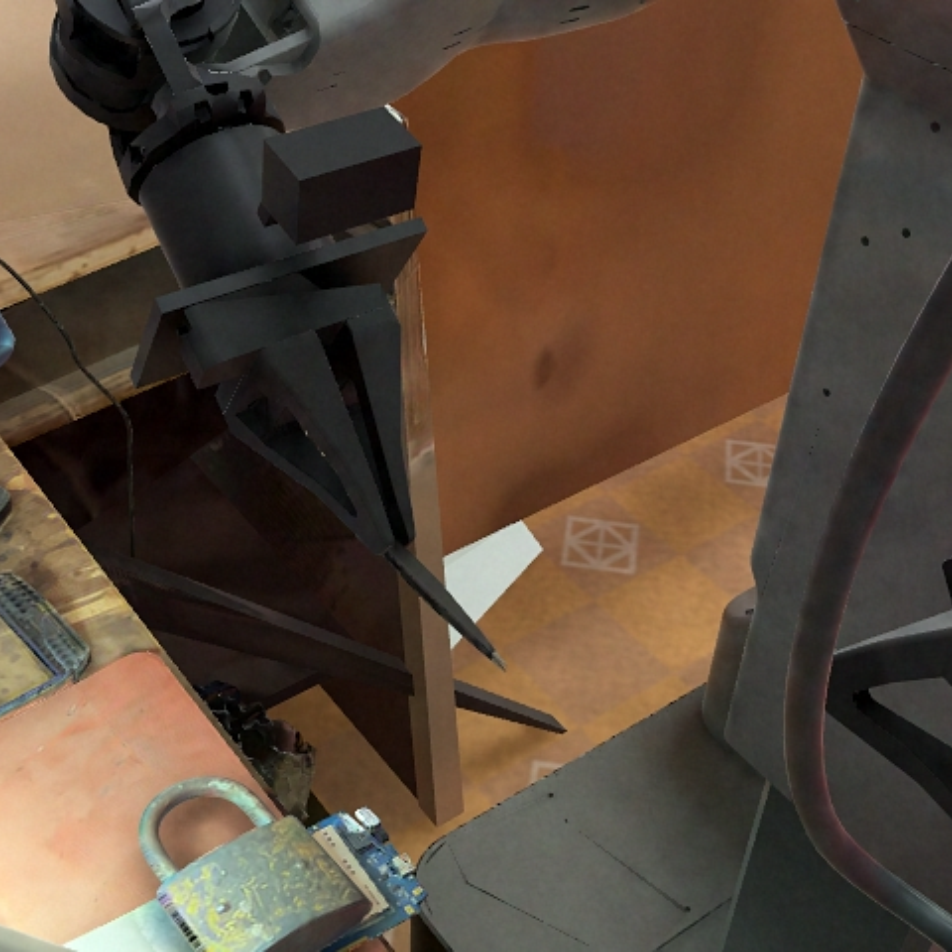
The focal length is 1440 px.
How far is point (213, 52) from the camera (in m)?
0.521
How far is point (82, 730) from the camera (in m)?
0.515
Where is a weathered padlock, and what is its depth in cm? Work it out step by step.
Location: (304, 911)
Opposite edges: (180, 930), (300, 823)
Size in the image = sqrt((300 - 180)^2 + (930 - 823)^2) = 161 px
Actual size ≈ 5.0 cm
Depth = focal length * actual size / size in the image = 1440 * 5.0 / 161 = 44.7 cm
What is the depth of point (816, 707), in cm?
20.5
